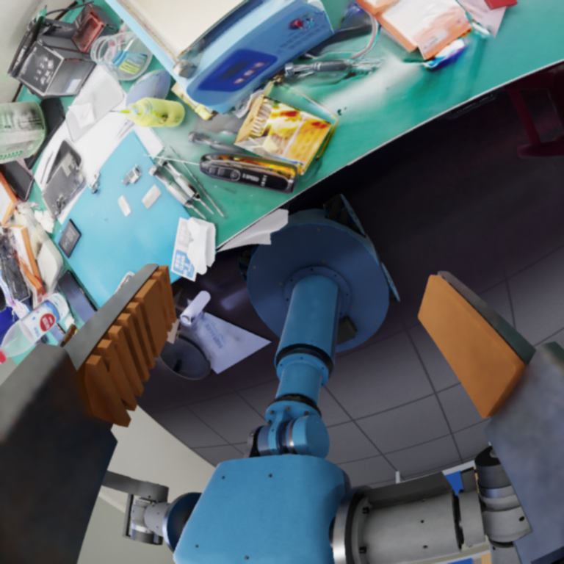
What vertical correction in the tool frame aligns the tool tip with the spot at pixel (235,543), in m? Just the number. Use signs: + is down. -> 0.416
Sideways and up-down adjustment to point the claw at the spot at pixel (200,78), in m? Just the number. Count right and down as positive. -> [-0.078, -0.111]
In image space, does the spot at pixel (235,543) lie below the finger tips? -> yes
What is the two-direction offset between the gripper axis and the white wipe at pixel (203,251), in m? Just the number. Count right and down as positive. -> [-0.110, 0.101]
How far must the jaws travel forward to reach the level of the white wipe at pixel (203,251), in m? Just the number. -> 0.303
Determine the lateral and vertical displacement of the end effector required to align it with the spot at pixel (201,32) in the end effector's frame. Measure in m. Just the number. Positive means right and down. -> [-0.074, -0.155]
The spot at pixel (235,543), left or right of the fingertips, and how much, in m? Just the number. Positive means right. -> -0.071
